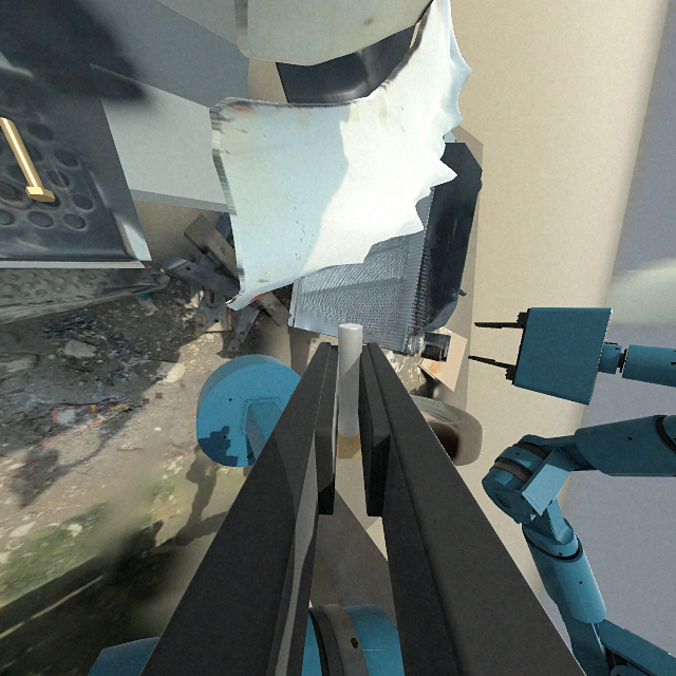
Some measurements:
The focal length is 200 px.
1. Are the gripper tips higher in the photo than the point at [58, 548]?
yes
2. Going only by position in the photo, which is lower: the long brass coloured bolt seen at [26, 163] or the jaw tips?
the jaw tips
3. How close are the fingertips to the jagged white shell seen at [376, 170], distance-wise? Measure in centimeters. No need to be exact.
15
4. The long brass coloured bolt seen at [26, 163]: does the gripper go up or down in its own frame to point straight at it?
up
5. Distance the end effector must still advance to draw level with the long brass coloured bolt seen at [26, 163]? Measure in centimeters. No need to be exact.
14
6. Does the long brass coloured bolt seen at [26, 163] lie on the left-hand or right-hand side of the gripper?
left
